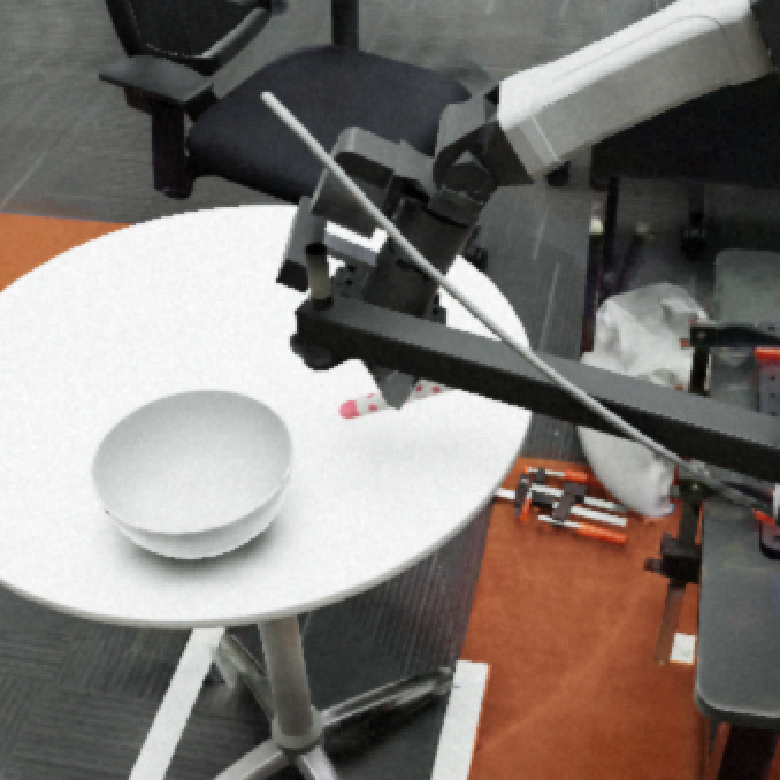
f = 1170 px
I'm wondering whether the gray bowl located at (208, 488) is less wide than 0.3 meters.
yes

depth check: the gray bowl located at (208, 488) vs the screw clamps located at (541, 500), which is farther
the screw clamps

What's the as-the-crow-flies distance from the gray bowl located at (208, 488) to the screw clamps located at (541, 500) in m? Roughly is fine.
1.0 meters

